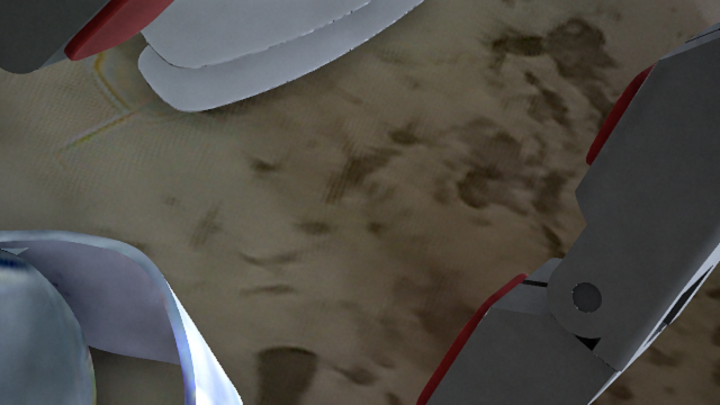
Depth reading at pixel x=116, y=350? about 60.9 centimetres
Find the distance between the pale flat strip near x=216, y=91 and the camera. about 63.8 centimetres
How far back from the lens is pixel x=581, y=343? about 42.4 centimetres
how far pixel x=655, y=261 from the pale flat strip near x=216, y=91 about 24.9 centimetres
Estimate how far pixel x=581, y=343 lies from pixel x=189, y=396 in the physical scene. about 15.4 centimetres
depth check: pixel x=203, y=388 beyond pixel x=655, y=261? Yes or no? yes
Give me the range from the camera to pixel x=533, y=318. about 42.7 centimetres
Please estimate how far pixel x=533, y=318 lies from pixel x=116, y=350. about 20.8 centimetres
